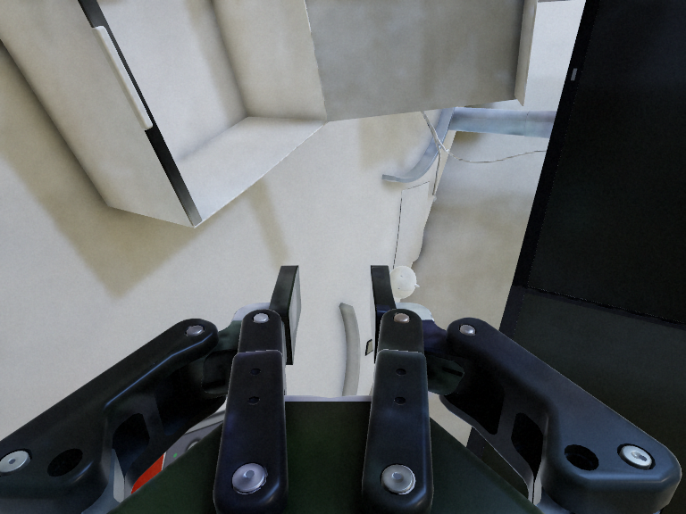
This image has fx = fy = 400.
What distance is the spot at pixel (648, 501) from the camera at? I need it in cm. roughly 7.2 centimeters
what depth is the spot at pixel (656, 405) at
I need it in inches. roughly 16.7 inches
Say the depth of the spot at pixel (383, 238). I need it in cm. roughly 61.3 centimeters
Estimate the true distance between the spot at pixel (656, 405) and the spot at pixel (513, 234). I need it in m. roughly 0.360 meters
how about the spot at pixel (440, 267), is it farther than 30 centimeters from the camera yes
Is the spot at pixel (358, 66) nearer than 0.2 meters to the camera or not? no
